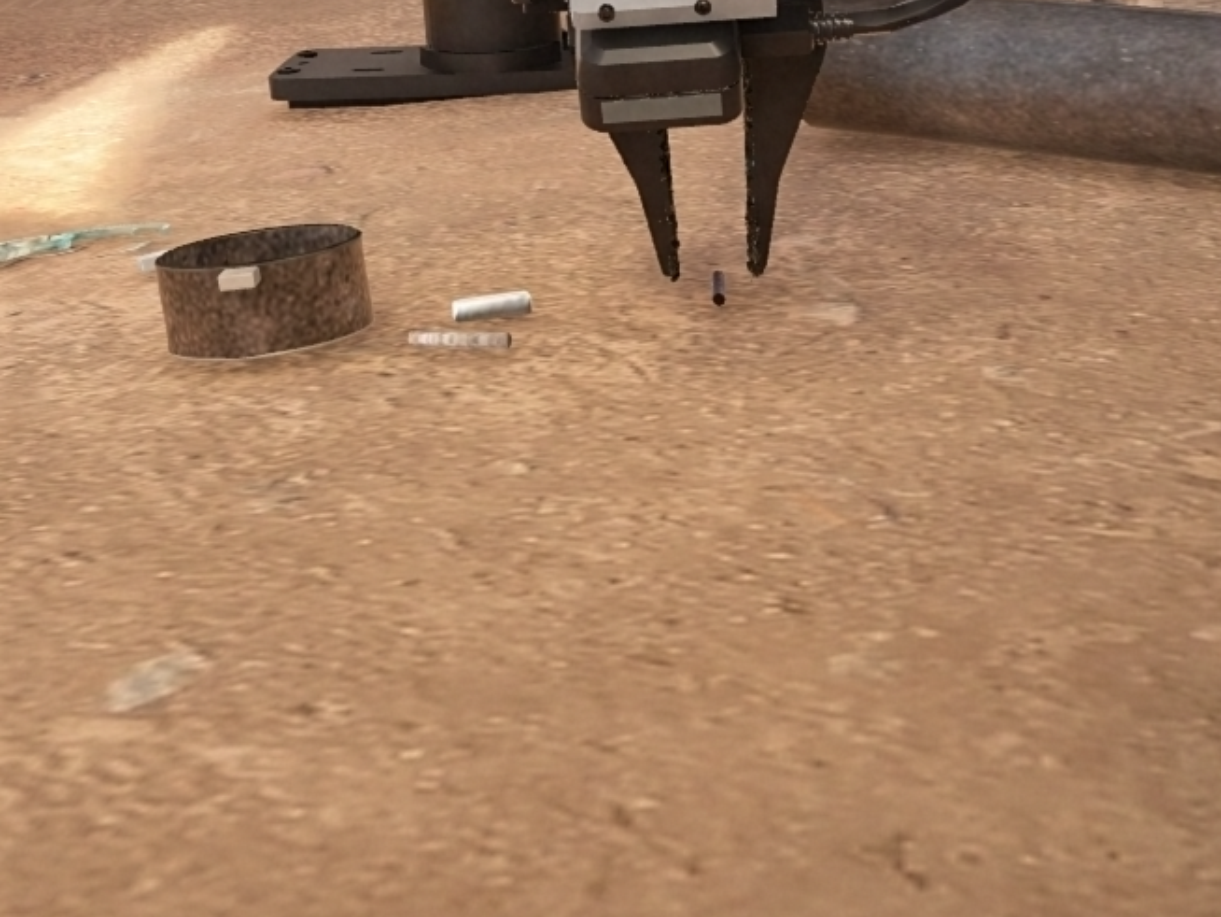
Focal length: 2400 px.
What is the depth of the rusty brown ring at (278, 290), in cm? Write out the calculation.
Real size ≈ 5.8 cm
Endpoints: (162, 308), (367, 277)
Size in pixels = √((367 - 162)² + (308 - 277)²) = 207 px
Depth = focal length × real size / size in pixels = 2400 × 5.8 / 207 = 67.2 cm
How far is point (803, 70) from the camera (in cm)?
66.1
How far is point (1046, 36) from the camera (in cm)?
84.7
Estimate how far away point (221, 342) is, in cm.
66.9
